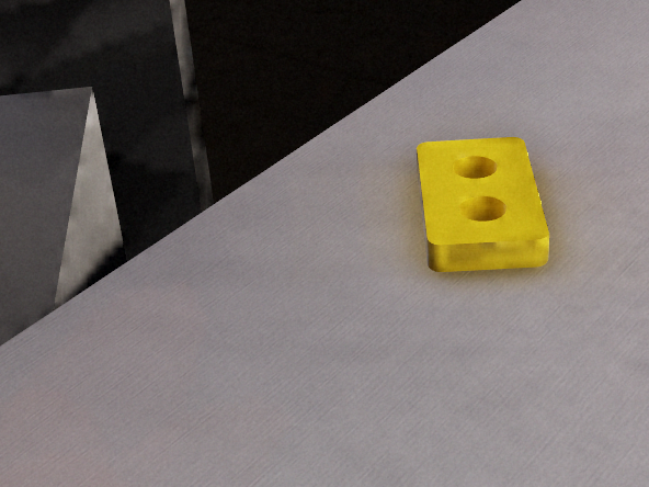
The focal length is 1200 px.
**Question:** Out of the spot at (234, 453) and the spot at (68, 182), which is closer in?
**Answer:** the spot at (234, 453)

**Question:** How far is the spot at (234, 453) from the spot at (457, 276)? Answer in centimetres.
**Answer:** 7.5 cm

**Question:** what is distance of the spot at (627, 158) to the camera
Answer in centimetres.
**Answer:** 32.4 cm

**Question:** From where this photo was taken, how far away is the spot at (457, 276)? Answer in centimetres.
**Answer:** 28.4 cm

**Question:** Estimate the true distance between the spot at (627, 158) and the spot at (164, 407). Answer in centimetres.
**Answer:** 14.8 cm

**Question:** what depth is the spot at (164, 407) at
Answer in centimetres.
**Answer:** 25.3 cm

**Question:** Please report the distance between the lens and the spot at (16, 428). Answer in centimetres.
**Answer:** 25.1 cm

